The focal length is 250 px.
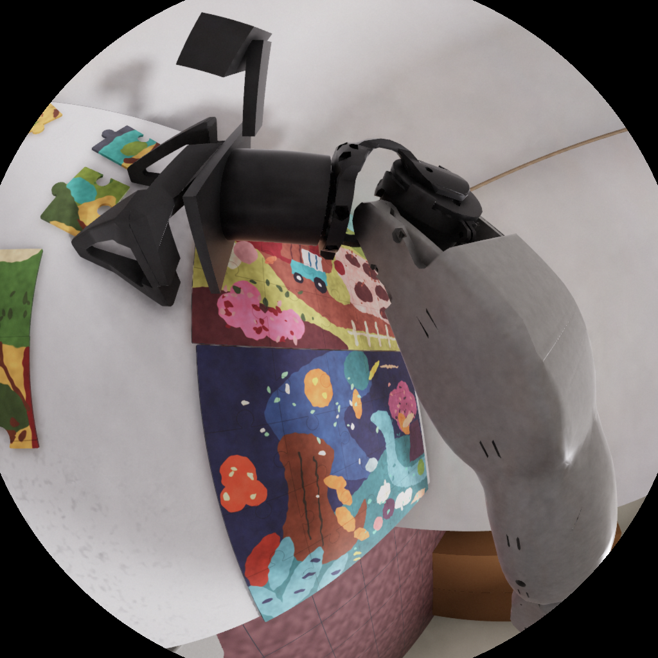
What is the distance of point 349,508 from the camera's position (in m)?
0.193

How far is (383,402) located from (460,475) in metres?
0.205

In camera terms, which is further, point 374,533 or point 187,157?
point 374,533

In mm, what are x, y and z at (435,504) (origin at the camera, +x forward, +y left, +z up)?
(322, -183, -301)

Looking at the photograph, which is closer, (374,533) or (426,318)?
(426,318)

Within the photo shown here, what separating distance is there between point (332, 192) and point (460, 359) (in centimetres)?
10.2

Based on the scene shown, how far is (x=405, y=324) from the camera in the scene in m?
0.130

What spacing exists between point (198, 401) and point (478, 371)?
6.20 inches

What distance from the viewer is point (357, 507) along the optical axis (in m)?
0.200

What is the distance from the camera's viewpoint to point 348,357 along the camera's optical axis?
25.9cm

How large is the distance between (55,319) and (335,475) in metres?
0.241

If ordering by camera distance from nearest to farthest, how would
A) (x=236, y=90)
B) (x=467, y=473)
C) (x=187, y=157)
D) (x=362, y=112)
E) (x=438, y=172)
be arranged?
1. (x=187, y=157)
2. (x=438, y=172)
3. (x=236, y=90)
4. (x=362, y=112)
5. (x=467, y=473)

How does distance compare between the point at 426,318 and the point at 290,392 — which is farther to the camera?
the point at 290,392

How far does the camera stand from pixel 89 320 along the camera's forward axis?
0.097 metres

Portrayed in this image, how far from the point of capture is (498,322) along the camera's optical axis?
79mm

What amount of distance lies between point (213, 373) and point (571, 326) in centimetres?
21.4

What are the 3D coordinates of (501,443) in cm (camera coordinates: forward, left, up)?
(9.0, -8.3, -5.5)

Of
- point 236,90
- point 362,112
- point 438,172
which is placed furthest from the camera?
point 362,112

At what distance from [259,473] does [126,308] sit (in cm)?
14.1

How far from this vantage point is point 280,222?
0.378 feet

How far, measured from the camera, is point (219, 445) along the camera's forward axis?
0.444 ft

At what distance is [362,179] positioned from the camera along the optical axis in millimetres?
305

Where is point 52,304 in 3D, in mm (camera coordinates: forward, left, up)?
(78, 161, 14)
